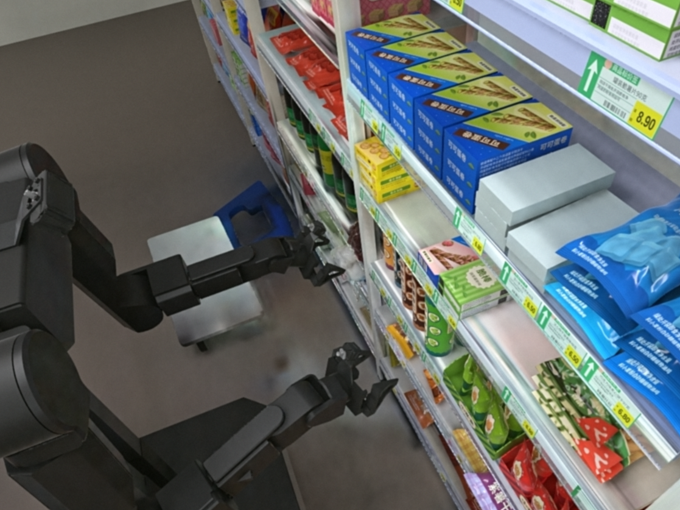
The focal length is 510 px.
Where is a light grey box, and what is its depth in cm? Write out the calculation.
Pixel: (551, 177)
Opposite edges: (489, 204), (603, 162)
Size in pixels = sqrt((603 - 489)^2 + (204 - 162)^2) = 121 px
Real size: about 16.1 cm
Depth = focal length * real size / size in pixels = 510 * 16.1 / 121 = 67.9 cm
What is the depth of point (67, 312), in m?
0.672
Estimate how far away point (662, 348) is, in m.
0.495
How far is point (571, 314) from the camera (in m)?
0.574
